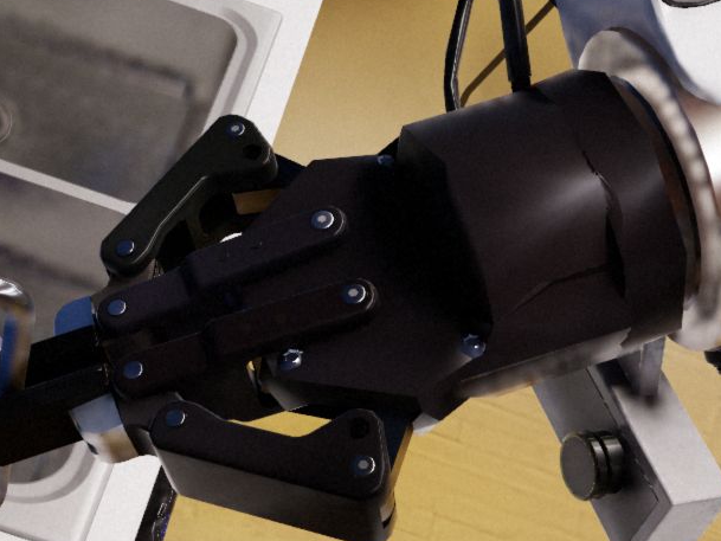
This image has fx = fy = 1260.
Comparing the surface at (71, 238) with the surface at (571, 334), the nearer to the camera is the surface at (571, 334).
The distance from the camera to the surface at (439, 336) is 0.3 metres.
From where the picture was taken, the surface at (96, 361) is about 0.3 metres away.
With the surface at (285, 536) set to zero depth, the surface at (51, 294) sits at -0.8 metres.
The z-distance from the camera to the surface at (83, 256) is 1.4 metres.
